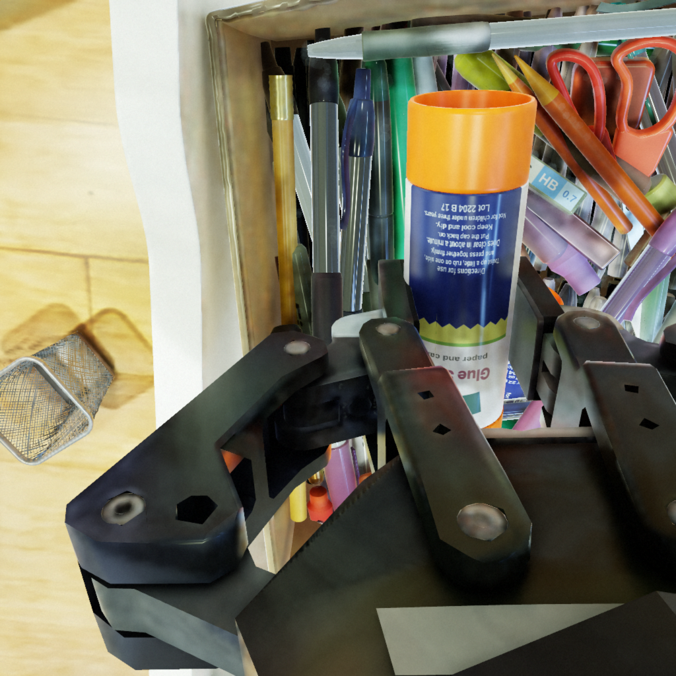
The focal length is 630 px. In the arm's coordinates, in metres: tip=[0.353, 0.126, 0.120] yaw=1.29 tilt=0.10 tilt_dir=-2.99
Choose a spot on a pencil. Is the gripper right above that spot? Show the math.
Pencil: pixel (280, 127)
Where the gripper would land: (426, 226)
Offset right in the image ≈ -0.052 m
Offset up in the image ≈ 0.038 m
Image right, in the arm's axes = (cos(yaw), sin(yaw)) = (cos(1.29), sin(1.29)) = (0.277, 0.961)
Image up, in the arm's axes = (-sin(yaw), cos(yaw)) = (-0.961, 0.277)
Move = offset right · image right + offset up · image up = -0.052 · (0.277, 0.961) + 0.038 · (-0.961, 0.277) = (-0.051, -0.039) m
Goal = tip + move = (0.353, 0.126) + (-0.051, -0.039) = (0.302, 0.087) m
Distance to move = √((-0.051)² + (-0.039)²) = 0.064 m
Lined up (within 0.02 m)? 0.064 ≥ 0.02, so no
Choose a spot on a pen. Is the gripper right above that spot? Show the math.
Pen: pixel (585, 30)
Where the gripper would land: (426, 226)
Offset right in the image ≈ 0.044 m
Offset up in the image ≈ 0.064 m
Image right, in the arm's axes = (cos(yaw), sin(yaw)) = (cos(1.29), sin(1.29)) = (0.277, 0.961)
Image up, in the arm's axes = (-sin(yaw), cos(yaw)) = (-0.961, 0.277)
Move = offset right · image right + offset up · image up = 0.044 · (0.277, 0.961) + 0.064 · (-0.961, 0.277) = (-0.049, 0.060) m
Goal = tip + move = (0.353, 0.126) + (-0.049, 0.060) = (0.304, 0.186) m
Distance to move = √((-0.049)² + 0.060²) = 0.077 m
Lined up (within 0.02 m)? 0.077 ≥ 0.02, so no
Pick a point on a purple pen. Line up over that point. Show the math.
Purple pen: pixel (624, 303)
Where the gripper would land: (426, 226)
Offset right in the image ≈ 0.071 m
Offset up in the image ≈ -0.025 m
Image right, in the arm's axes = (cos(yaw), sin(yaw)) = (cos(1.29), sin(1.29)) = (0.277, 0.961)
Image up, in the arm's axes = (-sin(yaw), cos(yaw)) = (-0.961, 0.277)
Move = offset right · image right + offset up · image up = 0.071 · (0.277, 0.961) + (-0.025) · (-0.961, 0.277) = (0.044, 0.061) m
Goal = tip + move = (0.353, 0.126) + (0.044, 0.061) = (0.397, 0.187) m
Distance to move = √(0.044² + 0.061²) = 0.075 m
Lined up before the move (within 0.02 m)? 0.075 ≥ 0.02, so no
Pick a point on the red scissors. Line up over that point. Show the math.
Red scissors: pixel (647, 156)
Where the gripper would land: (426, 226)
Offset right in the image ≈ 0.078 m
Offset up in the image ≈ 0.023 m
Image right, in the arm's axes = (cos(yaw), sin(yaw)) = (cos(1.29), sin(1.29)) = (0.277, 0.961)
Image up, in the arm's axes = (-sin(yaw), cos(yaw)) = (-0.961, 0.277)
Move = offset right · image right + offset up · image up = 0.078 · (0.277, 0.961) + 0.023 · (-0.961, 0.277) = (0.000, 0.081) m
Goal = tip + move = (0.353, 0.126) + (0.000, 0.081) = (0.353, 0.207) m
Distance to move = √(0.000² + 0.081²) = 0.081 m
Lined up before the move (within 0.02 m)? 0.081 ≥ 0.02, so no
